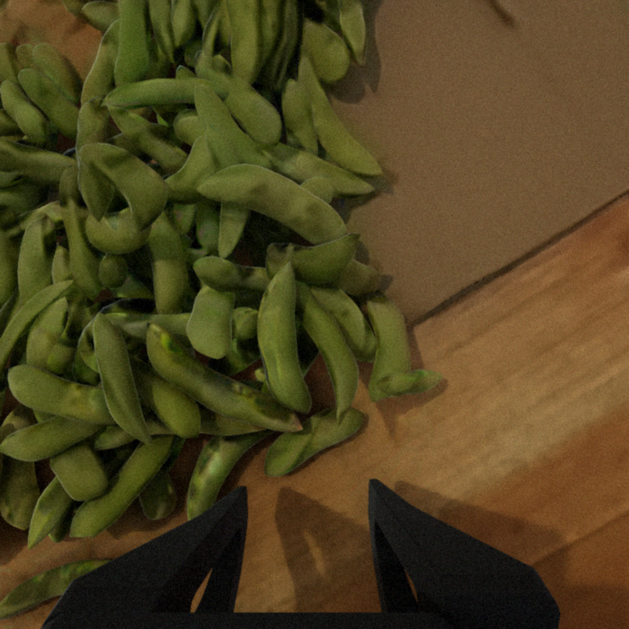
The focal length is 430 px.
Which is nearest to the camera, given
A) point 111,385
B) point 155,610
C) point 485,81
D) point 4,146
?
point 155,610

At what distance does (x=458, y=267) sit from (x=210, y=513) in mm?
129

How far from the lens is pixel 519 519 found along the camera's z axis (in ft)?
0.561

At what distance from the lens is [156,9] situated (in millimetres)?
178

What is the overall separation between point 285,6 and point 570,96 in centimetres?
12.5

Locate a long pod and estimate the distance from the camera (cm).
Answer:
(223, 395), 14.9 cm

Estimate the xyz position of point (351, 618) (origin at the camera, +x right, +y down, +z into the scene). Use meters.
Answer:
(0.006, 0.051, 0.071)

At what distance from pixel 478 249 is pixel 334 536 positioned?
0.428 ft

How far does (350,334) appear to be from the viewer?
0.162 m

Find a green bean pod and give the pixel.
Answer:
[296,452]

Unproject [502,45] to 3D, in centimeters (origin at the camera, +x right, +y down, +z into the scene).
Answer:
(8.2, -11.7, 18.5)

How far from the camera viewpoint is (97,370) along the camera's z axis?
0.145 meters

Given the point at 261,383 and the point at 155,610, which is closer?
the point at 155,610

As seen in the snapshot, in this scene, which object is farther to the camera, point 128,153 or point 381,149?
point 381,149

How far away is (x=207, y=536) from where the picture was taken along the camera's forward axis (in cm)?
10.2

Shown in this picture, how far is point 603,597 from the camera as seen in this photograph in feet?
0.552

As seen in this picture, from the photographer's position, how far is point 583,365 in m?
0.177

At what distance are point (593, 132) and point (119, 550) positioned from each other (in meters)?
0.261

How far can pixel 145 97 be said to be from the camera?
0.516ft
